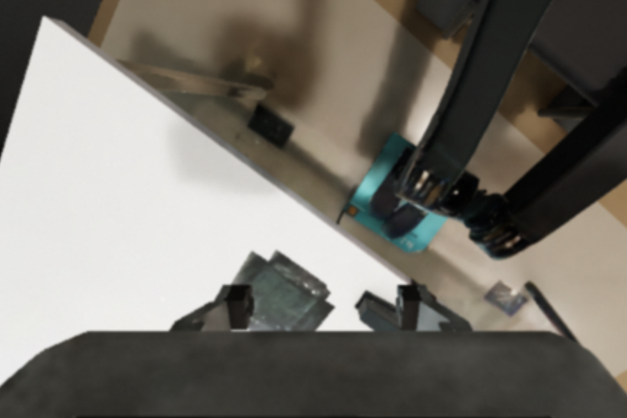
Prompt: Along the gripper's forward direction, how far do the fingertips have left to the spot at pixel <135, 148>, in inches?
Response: About 12.2 inches.

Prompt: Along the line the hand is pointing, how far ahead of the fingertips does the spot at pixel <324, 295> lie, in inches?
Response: About 10.3 inches.

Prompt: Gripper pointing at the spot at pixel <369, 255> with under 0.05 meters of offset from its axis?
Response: No.

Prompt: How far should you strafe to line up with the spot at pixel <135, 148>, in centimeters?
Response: Left: 27.2 centimeters.

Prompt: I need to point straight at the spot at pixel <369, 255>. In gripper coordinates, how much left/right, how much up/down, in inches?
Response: Right: 2.0 inches, down: 4.5 inches.

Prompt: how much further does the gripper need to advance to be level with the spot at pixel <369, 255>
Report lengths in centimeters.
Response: About 25.9 centimeters.

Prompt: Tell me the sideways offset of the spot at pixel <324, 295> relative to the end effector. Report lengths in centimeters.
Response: Left: 1.3 centimeters.

